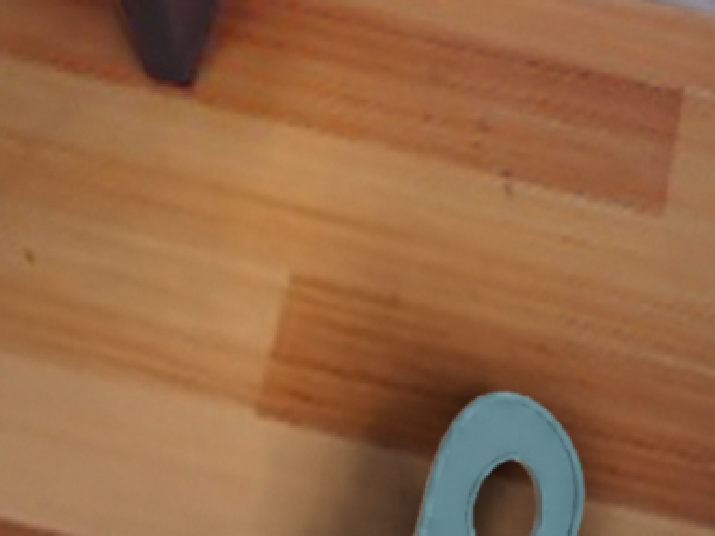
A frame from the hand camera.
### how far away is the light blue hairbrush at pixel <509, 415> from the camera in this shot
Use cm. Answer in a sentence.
The distance from the camera to the light blue hairbrush at pixel <509, 415> is 15.6 cm.

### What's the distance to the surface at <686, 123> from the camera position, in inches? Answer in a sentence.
The distance from the camera to the surface at <686, 123> is 7.2 in.

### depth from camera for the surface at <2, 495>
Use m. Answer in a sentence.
The distance between the lens and the surface at <2, 495> is 0.163 m.

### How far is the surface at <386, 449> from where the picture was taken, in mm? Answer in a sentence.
Seen from the camera, the surface at <386, 449> lies at a depth of 168 mm.

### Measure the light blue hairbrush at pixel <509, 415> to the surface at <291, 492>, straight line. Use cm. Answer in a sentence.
The light blue hairbrush at pixel <509, 415> and the surface at <291, 492> are 4.6 cm apart.

